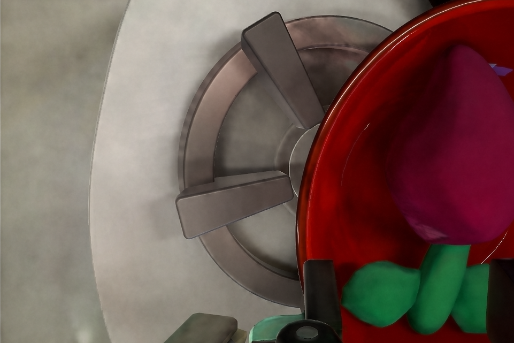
Where is the pink plush beet at (446, 199) left-right relative to the gripper fingers, and how far (m)? Answer in JSON. Count right as positive. -> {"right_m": 0.025}
With depth held fixed, what translation aligns the gripper with the spot at (311, 8) (m)? Answer in JSON. Positive means right and up. -> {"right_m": -0.023, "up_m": 0.070}
Fingertips: closer than 0.2 metres to the spot at (182, 221)? Answer in JSON. -> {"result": true}
How far should the fingers shift up or down, in the wrist frame, to be in line with the pink plush beet at (446, 199) (m)? Answer in JSON. Count up as positive. -> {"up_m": 0.004}
Tell me the along-axis distance from the gripper's tips to the pink plush beet at (446, 199). In m, please. Answer in JSON. -> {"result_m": 0.066}
Do you know how far the fingertips are from the spot at (376, 233) (m)? Answer in JSON. -> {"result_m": 0.105}
